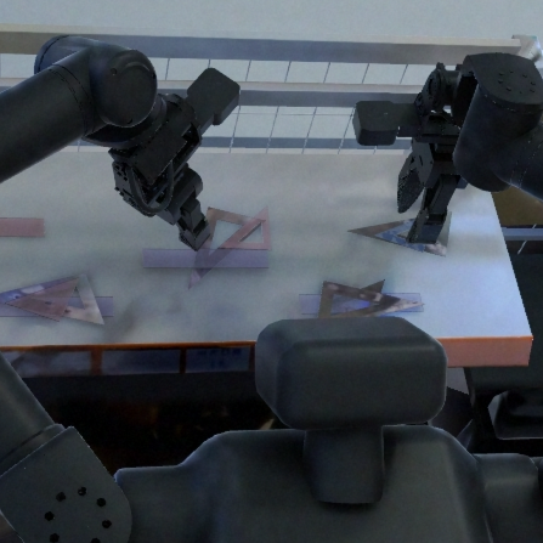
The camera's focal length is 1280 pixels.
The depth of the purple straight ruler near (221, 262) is 1.63 metres.
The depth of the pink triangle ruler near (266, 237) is 1.66 metres.
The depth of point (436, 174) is 1.54 metres.
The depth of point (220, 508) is 1.06 metres.
